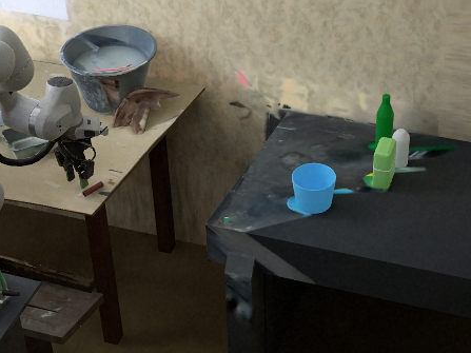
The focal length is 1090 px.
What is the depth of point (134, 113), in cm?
337.2
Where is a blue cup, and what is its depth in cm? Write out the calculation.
Location: (315, 177)
Edges: (314, 163), (314, 213)
Size in pixels = 213 − 163 = 50 px
True size ≈ 14.7 cm
Depth = focal length × true size / size in pixels = 1090 × 14.7 / 50 = 320.5 cm
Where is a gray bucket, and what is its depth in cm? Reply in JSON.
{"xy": [99, 66], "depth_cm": 341.8}
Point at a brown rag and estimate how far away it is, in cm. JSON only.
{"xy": [134, 102], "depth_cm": 338.2}
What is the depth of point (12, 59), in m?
2.507
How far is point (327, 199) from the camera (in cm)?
303.5
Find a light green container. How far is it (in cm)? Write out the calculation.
Location: (381, 162)
Edges: (382, 188), (386, 137)
Size in pixels = √((386 − 382)² + (188 − 137)²) = 51 px
True size ≈ 14.8 cm
Depth = focal length × true size / size in pixels = 1090 × 14.8 / 51 = 316.3 cm
